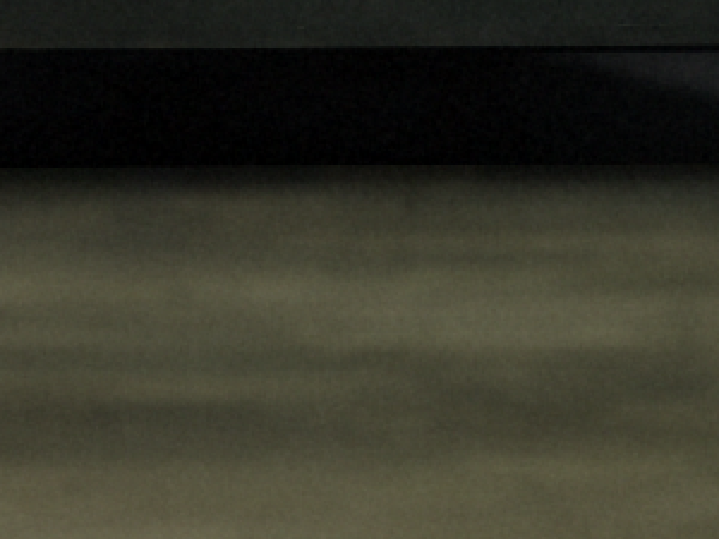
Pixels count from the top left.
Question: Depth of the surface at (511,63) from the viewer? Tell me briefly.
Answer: 28.8 cm or so.

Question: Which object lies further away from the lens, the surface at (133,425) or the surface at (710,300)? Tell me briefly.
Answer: The surface at (710,300) is more distant.

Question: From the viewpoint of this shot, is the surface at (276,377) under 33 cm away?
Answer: yes

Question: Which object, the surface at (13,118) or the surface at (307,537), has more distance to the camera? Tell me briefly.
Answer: The surface at (13,118) sits farther back.

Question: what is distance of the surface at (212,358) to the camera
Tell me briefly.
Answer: Looks like 22.6 cm.

